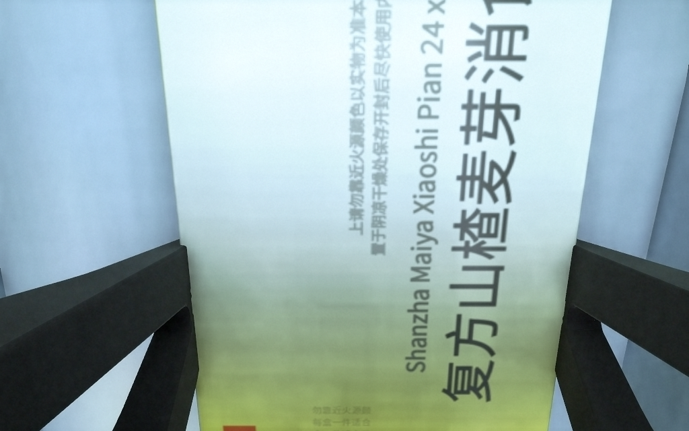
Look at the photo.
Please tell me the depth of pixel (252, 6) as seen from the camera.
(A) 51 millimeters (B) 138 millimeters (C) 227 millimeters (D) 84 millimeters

(D)

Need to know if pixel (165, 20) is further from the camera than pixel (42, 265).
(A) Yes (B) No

(B)

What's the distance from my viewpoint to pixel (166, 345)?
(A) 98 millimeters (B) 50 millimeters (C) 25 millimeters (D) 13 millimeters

(A)

